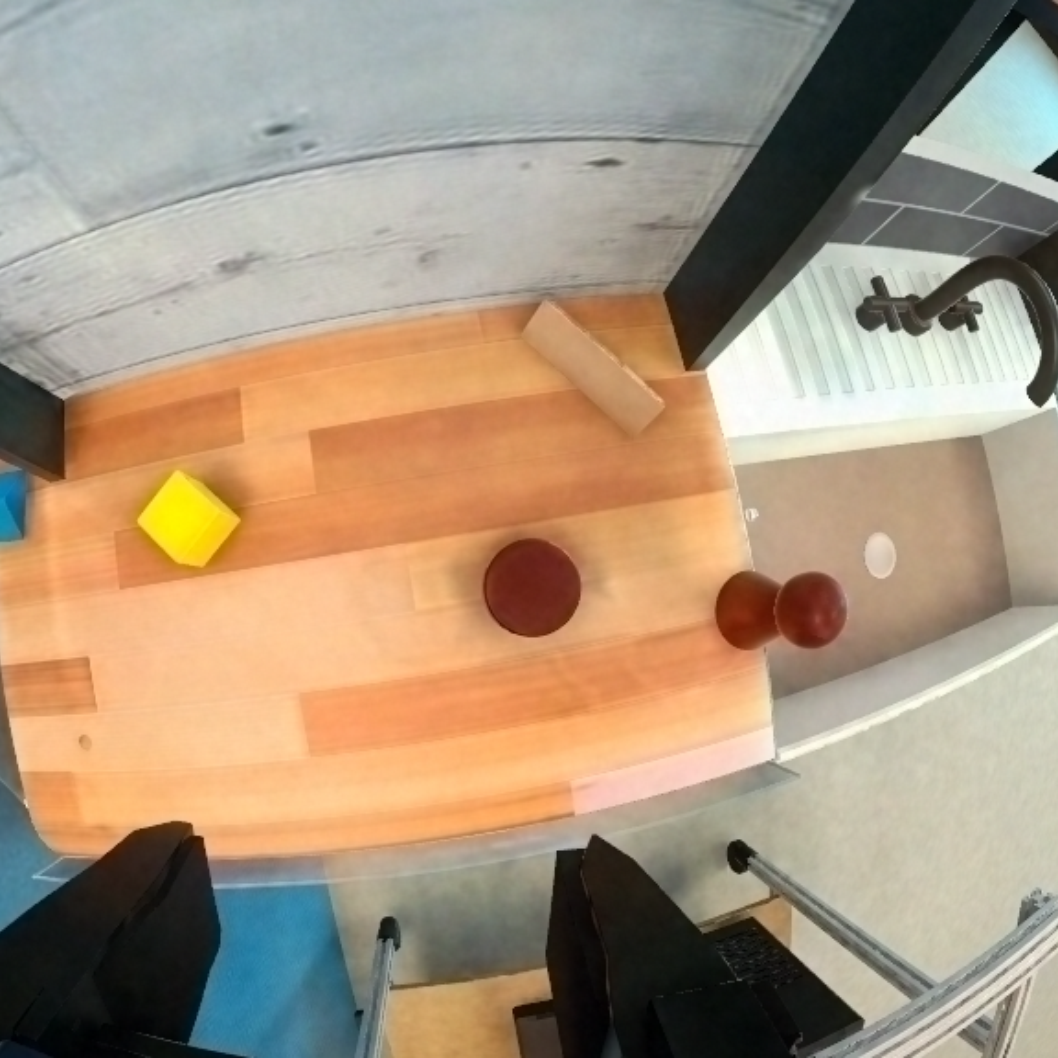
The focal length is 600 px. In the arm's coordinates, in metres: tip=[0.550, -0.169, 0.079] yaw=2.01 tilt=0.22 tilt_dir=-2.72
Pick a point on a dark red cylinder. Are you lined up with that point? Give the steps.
Dark red cylinder: at (529, 581)
Spot straight below the gripper: (417, 707)
Gap right in the image ≈ 0.048 m
Gap up in the image ≈ 0.056 m
Image right, in the arm's axes = (cos(yaw), sin(yaw)) = (cos(2.01), sin(2.01)) = (-0.425, 0.905)
Image up, in the arm's axes = (-sin(yaw), cos(yaw)) = (-0.905, -0.425)
Move = gap right × image right + gap up × image up = 0.048 × (-0.425, 0.905) + 0.056 × (-0.905, -0.425) = (-0.071, 0.020) m
New position = tip + move = (0.550, -0.169) + (-0.071, 0.020) = (0.479, -0.149) m
Distance to move = √((-0.071)² + 0.020²) = 0.074 m
Lined up (within 0.02 m)? 0.074 ≥ 0.02, so no
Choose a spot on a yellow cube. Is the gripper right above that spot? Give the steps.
Yellow cube: at (184, 528)
Spot straight below the gripper: (417, 707)
Gap right in the image ≈ -0.098 m
Gap up in the image ≈ 0.077 m
Image right, in the arm's axes = (cos(yaw), sin(yaw)) = (cos(2.01), sin(2.01)) = (-0.425, 0.905)
Image up, in the arm's axes = (-sin(yaw), cos(yaw)) = (-0.905, -0.425)
Move = gap right × image right + gap up × image up = -0.098 × (-0.425, 0.905) + 0.077 × (-0.905, -0.425) = (-0.028, -0.121) m
New position = tip + move = (0.550, -0.169) + (-0.028, -0.121) = (0.522, -0.290) m
Distance to move = √((-0.028)² + (-0.121)²) = 0.124 m
Lined up (within 0.02 m)? 0.124 ≥ 0.02, so no
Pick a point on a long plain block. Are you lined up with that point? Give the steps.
Long plain block: at (594, 362)
Spot straight below the gripper: (417, 707)
Gap right in the image ≈ 0.082 m
Gap up in the image ≈ 0.155 m
Image right, in the arm's axes = (cos(yaw), sin(yaw)) = (cos(2.01), sin(2.01)) = (-0.425, 0.905)
Image up, in the arm's axes = (-sin(yaw), cos(yaw)) = (-0.905, -0.425)
Move = gap right × image right + gap up × image up = 0.082 × (-0.425, 0.905) + 0.155 × (-0.905, -0.425) = (-0.175, 0.008) m
New position = tip + move = (0.550, -0.169) + (-0.175, 0.008) = (0.375, -0.161) m
Distance to move = √((-0.175)² + 0.008²) = 0.175 m
Lined up (within 0.02 m)? 0.175 ≥ 0.02, so no
